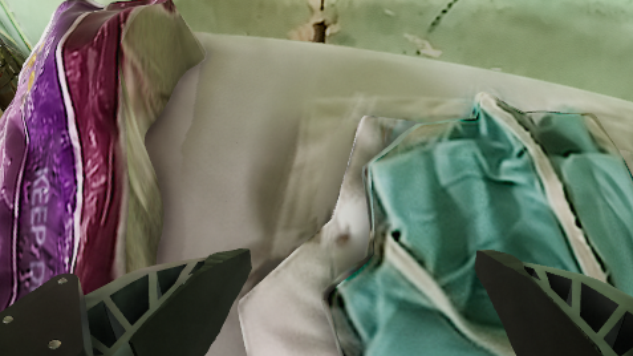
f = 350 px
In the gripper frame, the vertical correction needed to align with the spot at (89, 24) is 11 cm up.
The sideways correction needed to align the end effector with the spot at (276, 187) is 5 cm left.
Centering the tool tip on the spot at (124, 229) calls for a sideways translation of 10 cm left.
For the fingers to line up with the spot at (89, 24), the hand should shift 17 cm left.
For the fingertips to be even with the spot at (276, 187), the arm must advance 9 cm.
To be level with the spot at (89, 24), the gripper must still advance 6 cm.
